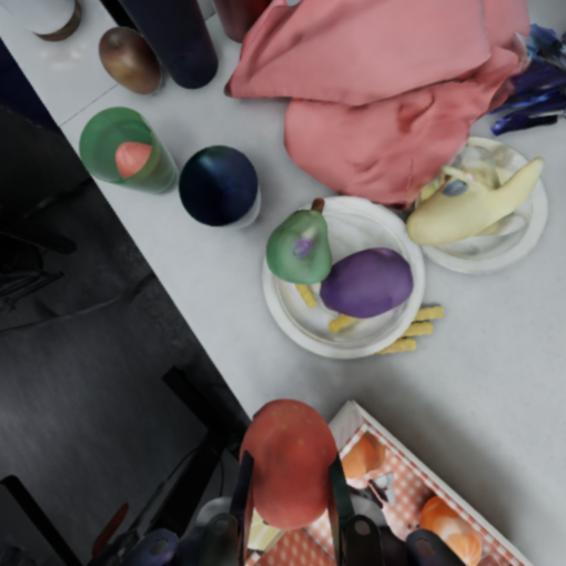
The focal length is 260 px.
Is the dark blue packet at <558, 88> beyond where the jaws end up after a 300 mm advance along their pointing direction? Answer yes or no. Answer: no
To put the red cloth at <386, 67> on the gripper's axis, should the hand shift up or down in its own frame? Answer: Shift up.
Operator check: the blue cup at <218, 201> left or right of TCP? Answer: Hmm, left.
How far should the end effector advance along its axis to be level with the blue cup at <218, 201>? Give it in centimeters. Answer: 17 cm in the pointing direction.
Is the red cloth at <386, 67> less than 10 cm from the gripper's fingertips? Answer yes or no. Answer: no
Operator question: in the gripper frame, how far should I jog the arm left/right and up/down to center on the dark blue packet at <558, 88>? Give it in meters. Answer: Move the gripper 0.29 m right and 0.30 m up.
